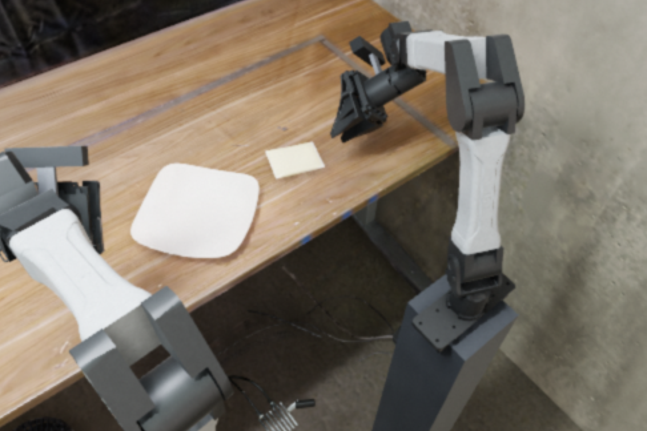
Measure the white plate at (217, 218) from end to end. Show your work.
Actual size ~ 21.2 cm
Endpoints: (142, 203), (251, 221)
Size in the image = sqrt((251 - 142)**2 + (221 - 203)**2) = 110 px
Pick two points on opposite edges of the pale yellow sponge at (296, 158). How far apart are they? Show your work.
Actual size ~ 10.3 cm
Endpoints: (270, 165), (318, 154)
Size in the image = sqrt((318 - 270)**2 + (165 - 154)**2) = 49 px
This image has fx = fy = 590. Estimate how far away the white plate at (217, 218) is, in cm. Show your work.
Depth = focal length * actual size / size in the image = 590 * 21.2 / 110 = 113.7 cm
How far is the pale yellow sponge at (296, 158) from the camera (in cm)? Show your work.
Depth = focal length * actual size / size in the image = 590 * 10.3 / 49 = 124.0 cm
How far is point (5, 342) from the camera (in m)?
0.950
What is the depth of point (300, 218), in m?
1.144
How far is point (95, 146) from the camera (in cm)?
122.9
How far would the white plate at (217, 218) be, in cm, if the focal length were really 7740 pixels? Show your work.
Depth = focal length * actual size / size in the image = 7740 * 21.2 / 110 = 1491.7 cm
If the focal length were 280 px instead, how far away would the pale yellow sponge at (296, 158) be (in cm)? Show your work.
Depth = focal length * actual size / size in the image = 280 * 10.3 / 49 = 58.9 cm
